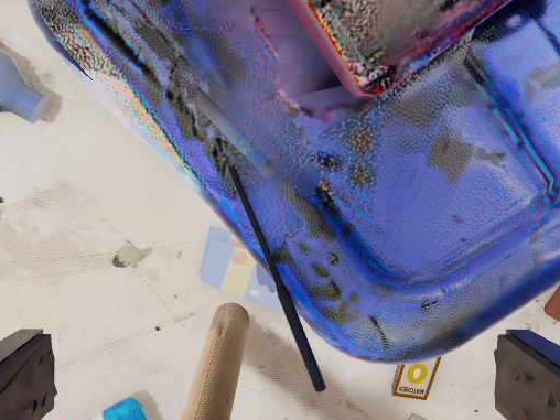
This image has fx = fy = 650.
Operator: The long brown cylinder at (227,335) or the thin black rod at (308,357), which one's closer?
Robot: the thin black rod
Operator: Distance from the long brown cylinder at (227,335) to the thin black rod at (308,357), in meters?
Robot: 0.318 meters
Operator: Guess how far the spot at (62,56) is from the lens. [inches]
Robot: 10.2 inches
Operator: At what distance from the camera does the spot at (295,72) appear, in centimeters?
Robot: 24.6 centimeters
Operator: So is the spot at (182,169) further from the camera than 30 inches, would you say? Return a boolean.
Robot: false
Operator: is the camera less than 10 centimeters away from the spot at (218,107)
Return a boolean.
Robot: false
